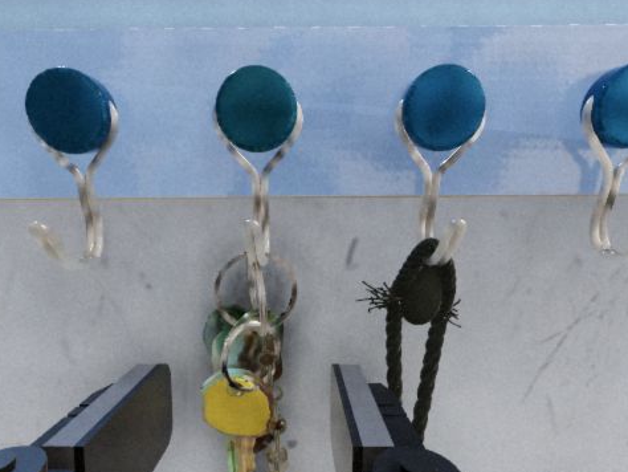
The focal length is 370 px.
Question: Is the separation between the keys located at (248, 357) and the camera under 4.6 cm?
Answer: no

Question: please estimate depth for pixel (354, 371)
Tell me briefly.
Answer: Close to 8.6 cm.

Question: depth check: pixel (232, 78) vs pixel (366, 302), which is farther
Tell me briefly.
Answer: Pixel (366, 302) lies farther out.

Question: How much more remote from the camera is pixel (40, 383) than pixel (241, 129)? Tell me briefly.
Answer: Close to 2.1 cm.

